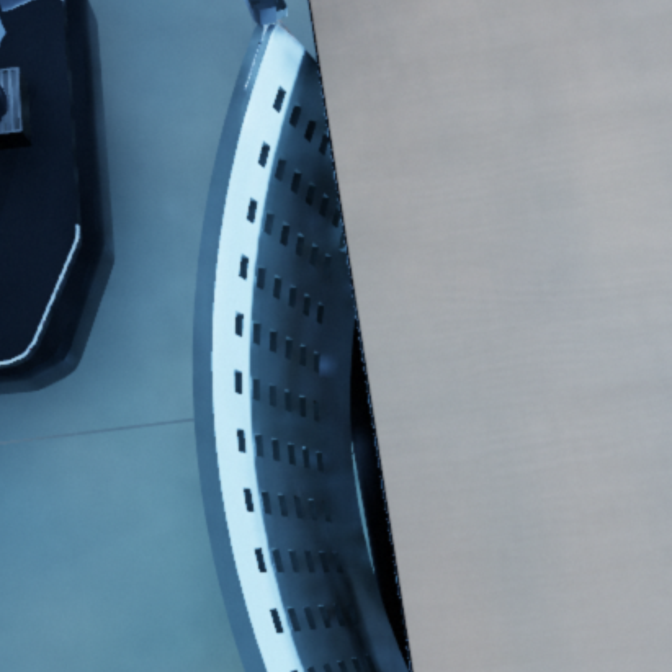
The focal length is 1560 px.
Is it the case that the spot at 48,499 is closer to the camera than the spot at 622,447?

No.

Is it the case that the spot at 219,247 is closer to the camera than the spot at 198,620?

Yes.

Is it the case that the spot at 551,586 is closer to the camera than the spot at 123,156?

Yes.

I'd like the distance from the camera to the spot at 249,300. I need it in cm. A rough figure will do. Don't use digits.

Eighty-eight centimetres.

